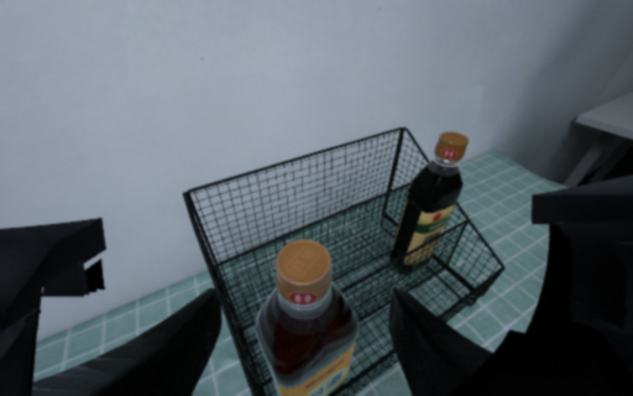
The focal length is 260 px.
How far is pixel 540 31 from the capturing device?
2.042 feet

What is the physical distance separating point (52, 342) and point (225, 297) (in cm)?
32.8

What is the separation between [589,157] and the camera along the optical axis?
1359mm

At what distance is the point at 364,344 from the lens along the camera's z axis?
1.287ft

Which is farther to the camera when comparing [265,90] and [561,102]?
[561,102]

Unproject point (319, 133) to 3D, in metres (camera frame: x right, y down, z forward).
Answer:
(0.005, -0.114, 0.450)

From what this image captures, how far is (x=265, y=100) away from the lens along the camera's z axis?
0.37m

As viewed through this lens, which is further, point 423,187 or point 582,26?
point 582,26

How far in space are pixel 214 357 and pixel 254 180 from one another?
0.27 m

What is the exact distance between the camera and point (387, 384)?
355 millimetres

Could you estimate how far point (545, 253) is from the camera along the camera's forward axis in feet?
1.73

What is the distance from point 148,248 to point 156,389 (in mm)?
393

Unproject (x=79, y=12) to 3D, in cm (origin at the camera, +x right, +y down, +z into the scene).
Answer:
(-21.5, -16.8, 23.4)

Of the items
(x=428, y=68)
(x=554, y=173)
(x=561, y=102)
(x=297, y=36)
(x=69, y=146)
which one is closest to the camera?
(x=69, y=146)

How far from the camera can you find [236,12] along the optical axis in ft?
0.96

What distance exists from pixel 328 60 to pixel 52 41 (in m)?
0.30

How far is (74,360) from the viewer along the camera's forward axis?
1.232 ft
